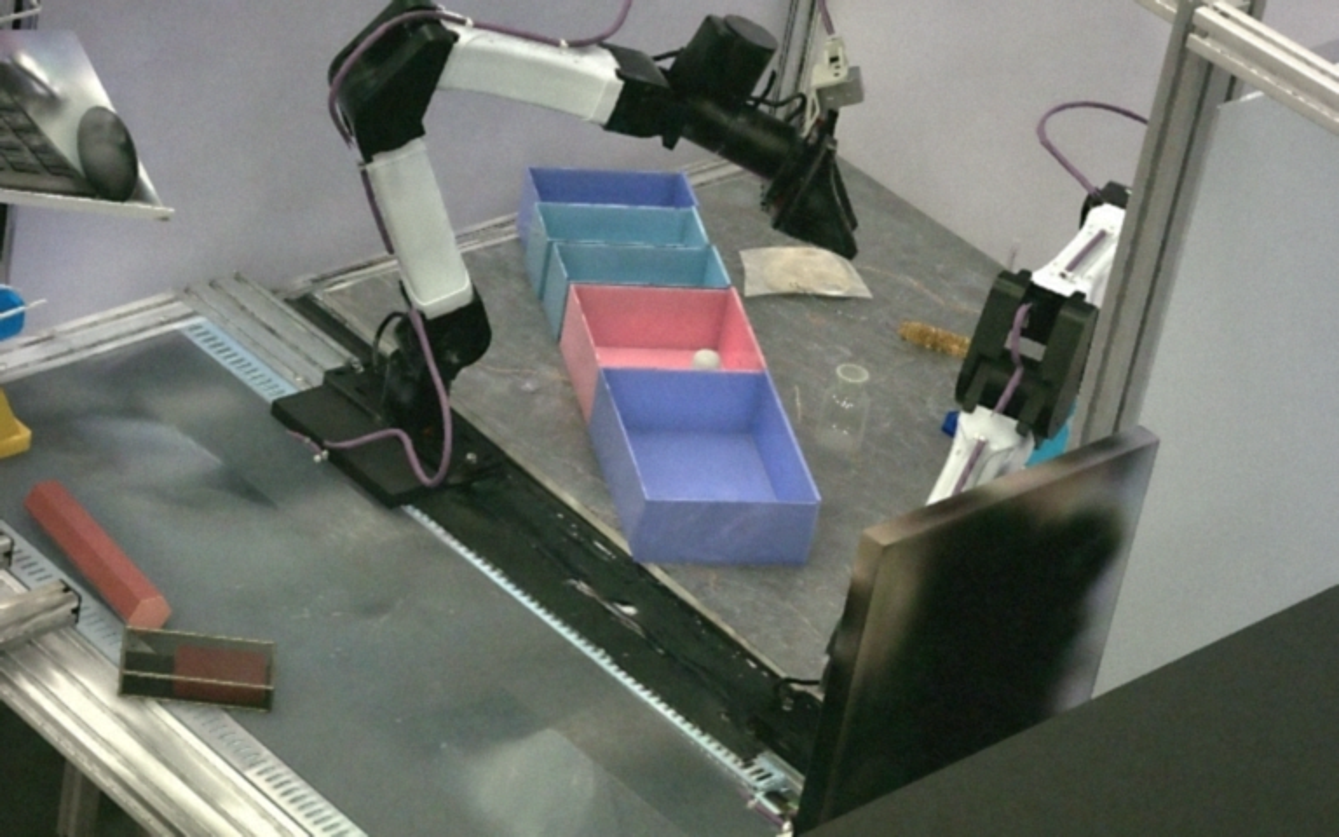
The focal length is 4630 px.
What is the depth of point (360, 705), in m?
3.99
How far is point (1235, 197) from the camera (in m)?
3.25
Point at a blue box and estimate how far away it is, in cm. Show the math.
Location: (729, 501)
Opposite edges: (599, 464), (808, 468)
Apparent size = sqrt((808 - 599)^2 + (468 - 464)^2) = 209 px
Real size ≈ 20.5 cm
Distance from the camera = focal length * real size / apparent size = 4630 * 20.5 / 209 = 454.1 cm
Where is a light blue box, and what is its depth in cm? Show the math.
Location: (642, 272)
Opposite edges: (544, 295), (700, 249)
Apparent size = sqrt((700 - 544)^2 + (295 - 249)^2) = 163 px
Real size ≈ 16.5 cm
Distance from the camera = focal length * real size / apparent size = 4630 * 16.5 / 163 = 468.7 cm
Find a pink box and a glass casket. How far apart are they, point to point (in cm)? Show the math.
Pink box: pixel (604, 318), depth ≈ 454.9 cm
Glass casket: pixel (159, 661), depth ≈ 395.3 cm
Offset across the image ≈ 48.2 cm
Depth offset = 454.9 - 395.3 = 59.6 cm
Distance = sqrt(offset across the image^2 + depth offset^2) = sqrt(48.2^2 + 59.6^2) = 76.7 cm
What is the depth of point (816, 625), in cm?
422.3
